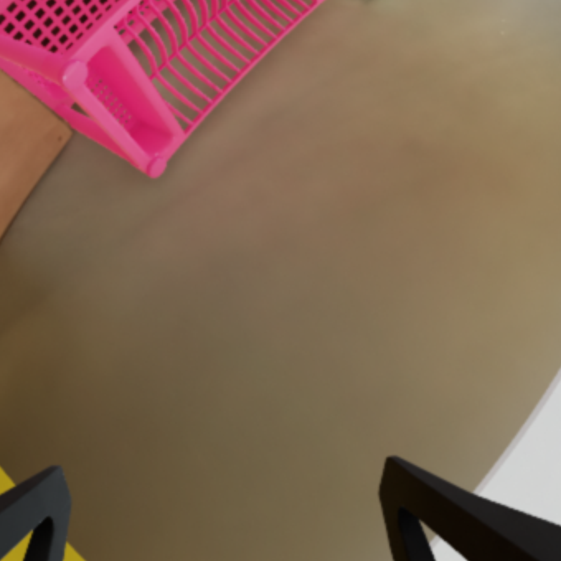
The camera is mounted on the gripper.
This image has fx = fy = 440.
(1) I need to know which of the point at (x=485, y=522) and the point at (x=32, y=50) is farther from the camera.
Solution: the point at (x=32, y=50)
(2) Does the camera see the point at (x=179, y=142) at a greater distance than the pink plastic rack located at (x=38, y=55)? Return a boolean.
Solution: true
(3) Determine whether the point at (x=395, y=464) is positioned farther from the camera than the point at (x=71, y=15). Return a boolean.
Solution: false
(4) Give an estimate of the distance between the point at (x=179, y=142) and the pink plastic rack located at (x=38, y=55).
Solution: approx. 226 mm
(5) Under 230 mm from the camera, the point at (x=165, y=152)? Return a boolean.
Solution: false
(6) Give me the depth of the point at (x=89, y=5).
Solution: approx. 544 mm
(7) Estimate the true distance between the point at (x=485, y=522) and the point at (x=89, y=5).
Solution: approx. 750 mm
